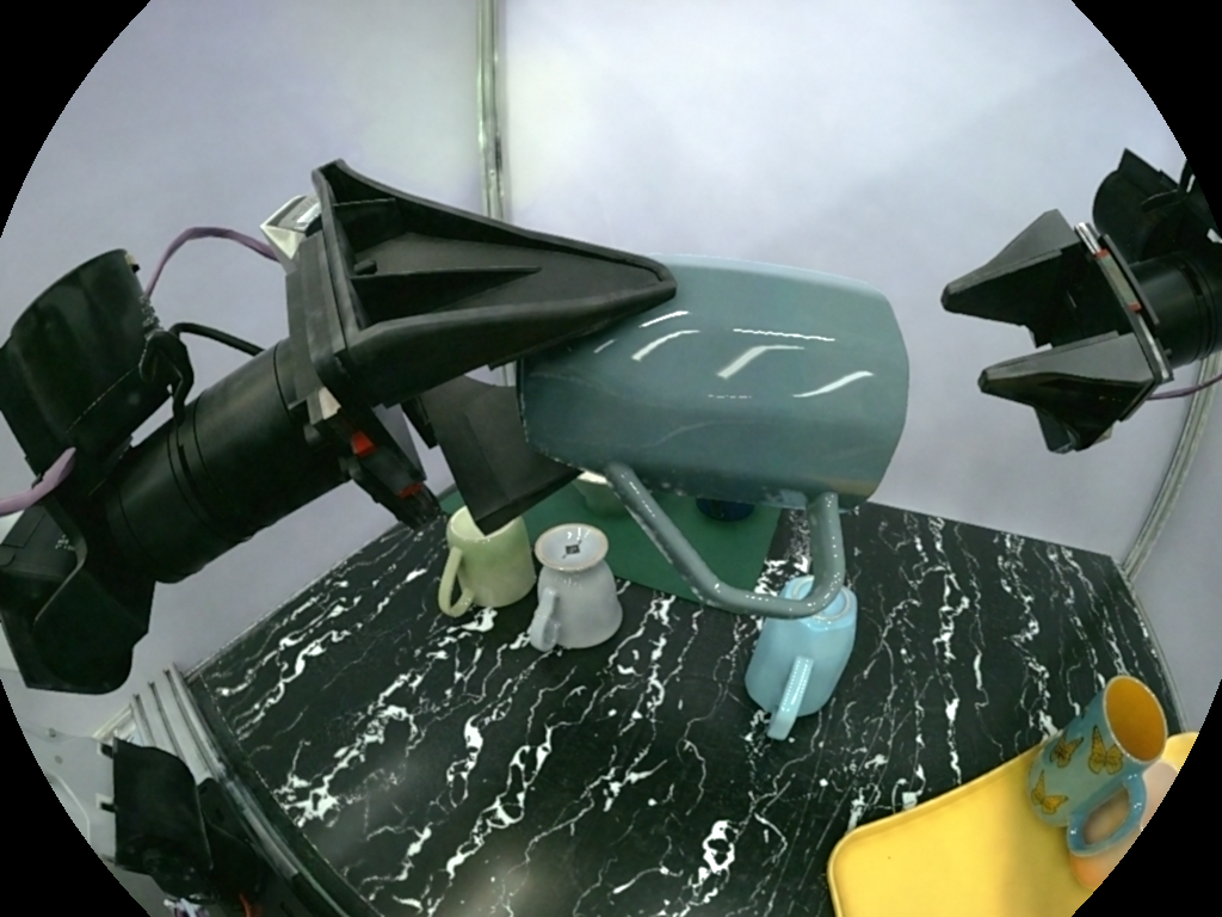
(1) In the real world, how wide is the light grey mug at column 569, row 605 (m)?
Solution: 0.073 m
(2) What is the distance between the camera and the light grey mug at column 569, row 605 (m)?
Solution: 0.389 m
